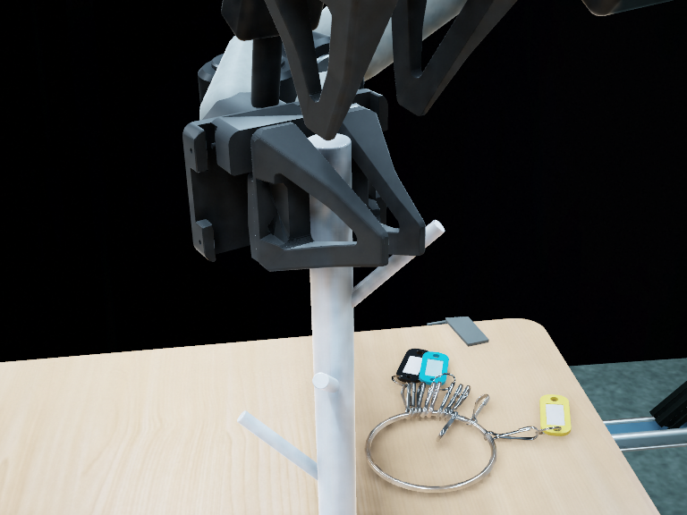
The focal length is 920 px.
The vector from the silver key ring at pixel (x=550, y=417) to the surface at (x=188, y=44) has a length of 109.2cm.
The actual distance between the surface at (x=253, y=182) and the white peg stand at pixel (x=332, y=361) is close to 9.7cm.
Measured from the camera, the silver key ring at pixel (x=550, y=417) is 65.1cm away.
